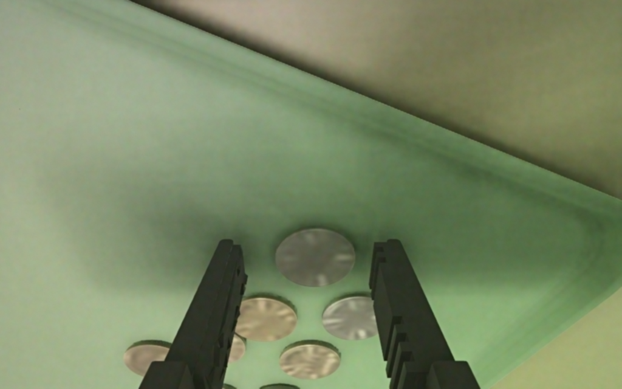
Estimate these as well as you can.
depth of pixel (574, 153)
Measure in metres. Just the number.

0.087

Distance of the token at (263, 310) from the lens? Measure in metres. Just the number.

0.112

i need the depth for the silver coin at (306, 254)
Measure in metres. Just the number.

0.099

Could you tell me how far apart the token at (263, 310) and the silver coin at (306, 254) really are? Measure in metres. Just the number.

0.029

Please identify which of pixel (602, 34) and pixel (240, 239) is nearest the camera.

pixel (602, 34)

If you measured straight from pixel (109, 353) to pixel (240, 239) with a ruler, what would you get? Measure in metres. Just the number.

0.081

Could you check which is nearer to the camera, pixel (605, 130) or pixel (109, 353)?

pixel (605, 130)

